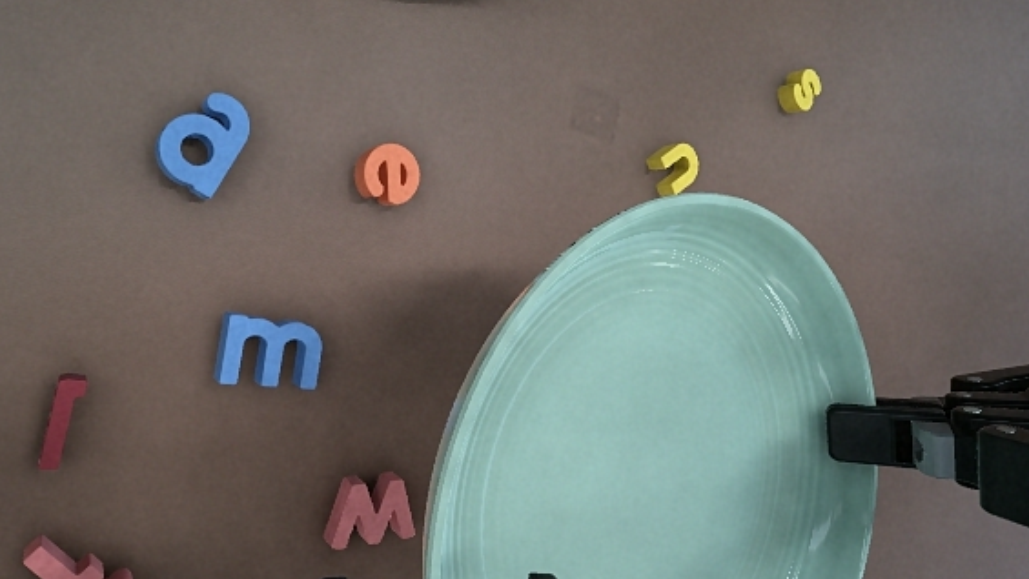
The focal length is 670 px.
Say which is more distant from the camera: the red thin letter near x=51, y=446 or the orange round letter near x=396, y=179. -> orange round letter
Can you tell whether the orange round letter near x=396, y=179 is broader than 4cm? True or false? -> False
